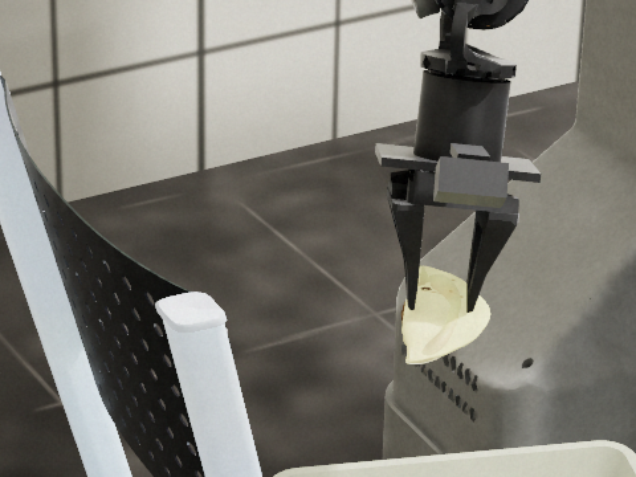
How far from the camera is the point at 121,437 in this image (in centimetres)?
259.0

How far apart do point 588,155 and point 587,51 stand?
95 mm

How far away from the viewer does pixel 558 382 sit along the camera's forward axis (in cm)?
202.5

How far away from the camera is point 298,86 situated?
10.496ft

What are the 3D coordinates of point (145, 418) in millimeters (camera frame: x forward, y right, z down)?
(1277, -93, 97)

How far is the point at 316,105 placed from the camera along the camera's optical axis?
3228 mm

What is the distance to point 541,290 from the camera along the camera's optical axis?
6.794 ft

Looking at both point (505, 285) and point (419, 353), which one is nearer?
point (419, 353)

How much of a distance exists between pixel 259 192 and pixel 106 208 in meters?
0.203

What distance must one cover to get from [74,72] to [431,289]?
4.953 ft

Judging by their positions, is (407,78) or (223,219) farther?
(407,78)

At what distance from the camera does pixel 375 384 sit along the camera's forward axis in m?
2.700

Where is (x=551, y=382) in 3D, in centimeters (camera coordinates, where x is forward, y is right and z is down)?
(202.2, 20.0, 12.3)

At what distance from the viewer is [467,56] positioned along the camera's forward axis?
1.482 m

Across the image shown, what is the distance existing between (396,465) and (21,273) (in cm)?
37.0

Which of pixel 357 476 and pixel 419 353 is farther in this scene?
pixel 357 476

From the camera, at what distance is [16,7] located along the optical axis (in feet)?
9.580
